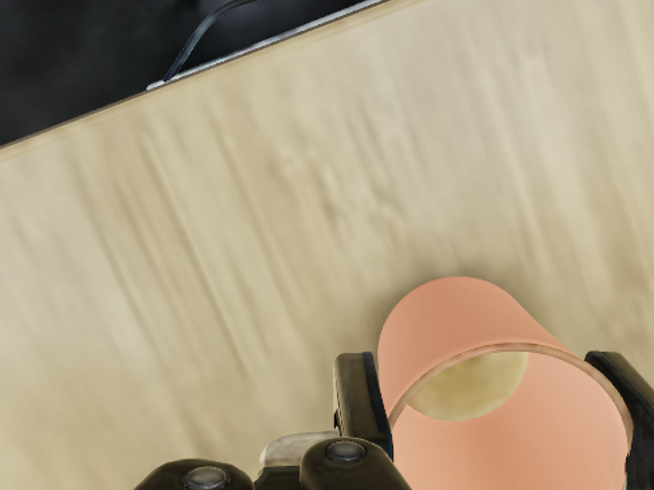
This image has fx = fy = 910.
| the small orange cup at (567, 466) distance from viewpoint (mm) | 162 |
| depth at the spot at (508, 104) (mm) | 185 |
| distance the small orange cup at (567, 466) to the spot at (595, 196) (mm) | 59 |
| distance from the spot at (246, 392) to the spot at (171, 301) (mm) | 26 |
